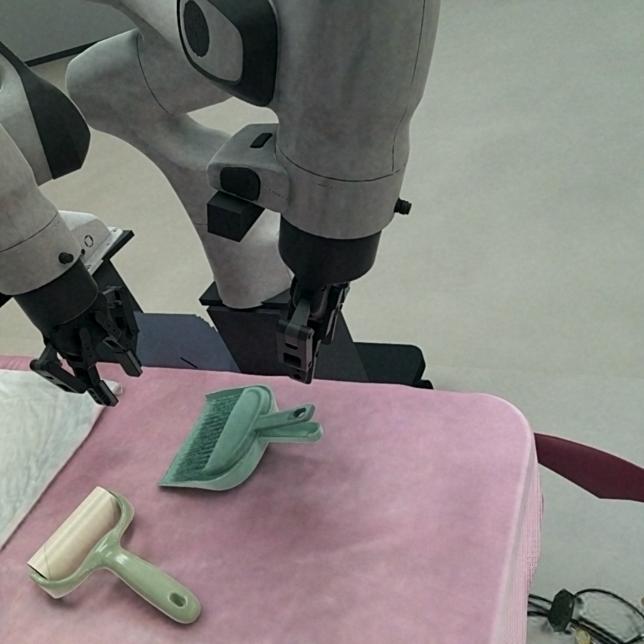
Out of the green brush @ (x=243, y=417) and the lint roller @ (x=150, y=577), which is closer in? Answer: lint roller
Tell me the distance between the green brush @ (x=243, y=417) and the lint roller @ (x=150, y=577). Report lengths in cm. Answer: 18.9
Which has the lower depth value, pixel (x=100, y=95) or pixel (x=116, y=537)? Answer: pixel (x=116, y=537)
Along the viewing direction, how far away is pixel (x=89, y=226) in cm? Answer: 123.7
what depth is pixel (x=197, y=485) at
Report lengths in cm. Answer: 68.4
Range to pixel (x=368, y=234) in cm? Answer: 42.1
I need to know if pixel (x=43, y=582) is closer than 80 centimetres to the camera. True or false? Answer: true
